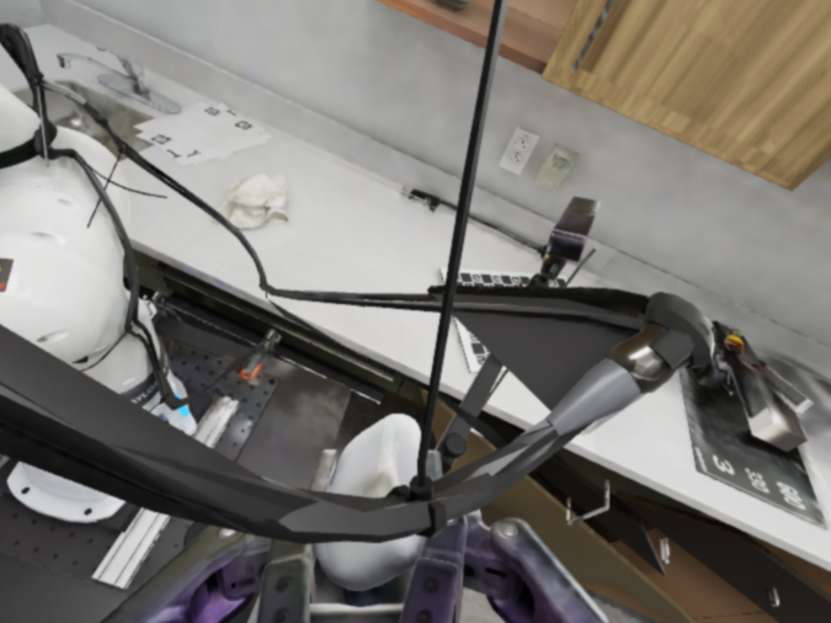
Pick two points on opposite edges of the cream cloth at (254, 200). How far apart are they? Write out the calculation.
True span ~ 15.2 cm
Endpoints: (223, 202), (287, 198)
Span in the image = sqrt((287 - 223)**2 + (202 - 198)**2) = 64 px
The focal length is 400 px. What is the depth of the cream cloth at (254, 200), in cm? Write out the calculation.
Depth = focal length * true span / span in the image = 400 * 15.2 / 64 = 95.0 cm
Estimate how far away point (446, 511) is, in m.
0.073
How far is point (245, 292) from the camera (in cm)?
84.4
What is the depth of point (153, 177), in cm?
97.6
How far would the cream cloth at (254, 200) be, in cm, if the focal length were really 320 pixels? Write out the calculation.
Depth = focal length * true span / span in the image = 320 * 15.2 / 64 = 76.0 cm
